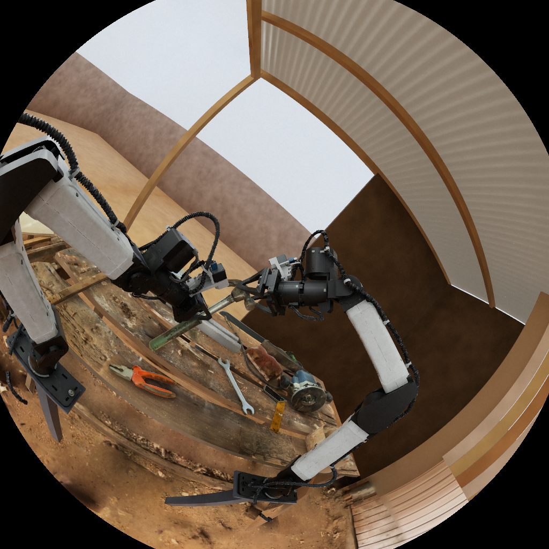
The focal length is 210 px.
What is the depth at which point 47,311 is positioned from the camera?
0.167m

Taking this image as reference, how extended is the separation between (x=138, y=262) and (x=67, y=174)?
166mm

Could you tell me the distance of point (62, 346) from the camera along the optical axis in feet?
0.662

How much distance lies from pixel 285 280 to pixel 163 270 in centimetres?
27.3

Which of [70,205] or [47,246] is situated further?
[47,246]

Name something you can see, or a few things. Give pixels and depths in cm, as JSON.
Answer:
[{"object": "orange pliers", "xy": [128, 375], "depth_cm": 38.2}, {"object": "blue electric router", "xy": [310, 393], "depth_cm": 77.3}, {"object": "open end wrench", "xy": [236, 388], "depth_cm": 64.4}]

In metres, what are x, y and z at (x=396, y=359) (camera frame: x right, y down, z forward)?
(0.219, 0.153, 0.304)

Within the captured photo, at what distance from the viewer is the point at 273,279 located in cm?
43.4

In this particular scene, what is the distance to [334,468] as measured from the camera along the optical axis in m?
0.298

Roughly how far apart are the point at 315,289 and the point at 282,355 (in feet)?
2.372

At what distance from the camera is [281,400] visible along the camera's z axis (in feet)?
2.455

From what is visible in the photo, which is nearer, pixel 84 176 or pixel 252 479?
pixel 84 176

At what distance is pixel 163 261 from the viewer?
1.029ft

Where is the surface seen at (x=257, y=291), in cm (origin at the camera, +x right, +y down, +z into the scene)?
(-3.5, 3.5, 42.3)

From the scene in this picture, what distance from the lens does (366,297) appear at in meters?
0.347

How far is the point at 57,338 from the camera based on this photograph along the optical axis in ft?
0.605

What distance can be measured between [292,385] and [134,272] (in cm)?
81.3

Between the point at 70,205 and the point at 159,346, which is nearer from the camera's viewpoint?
the point at 70,205
